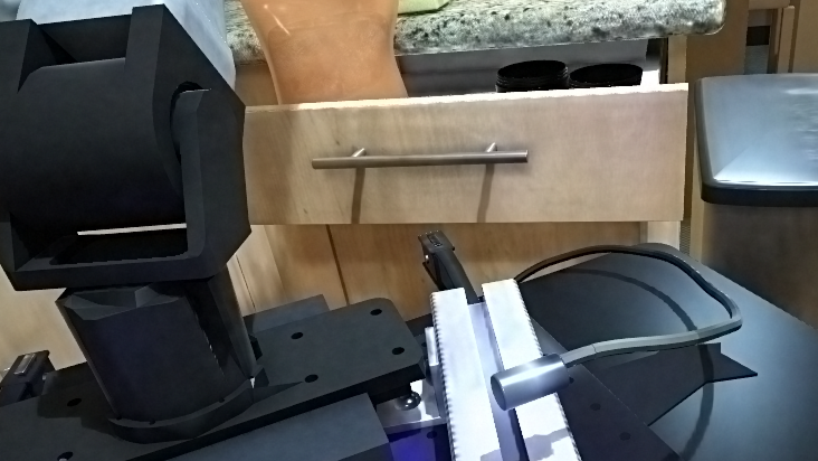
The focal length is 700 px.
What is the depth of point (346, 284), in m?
1.00
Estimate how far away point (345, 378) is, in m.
0.31
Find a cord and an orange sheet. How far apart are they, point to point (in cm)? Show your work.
Cord: at (709, 335), depth: about 25.6 cm
Orange sheet: at (323, 55), depth: about 66.6 cm
Offset across the image: about 36.3 cm
Depth offset = 66.6 - 25.6 = 41.0 cm
Total distance = sqrt(offset across the image^2 + depth offset^2) = sqrt(36.3^2 + 41.0^2) = 54.8 cm
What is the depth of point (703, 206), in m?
0.85
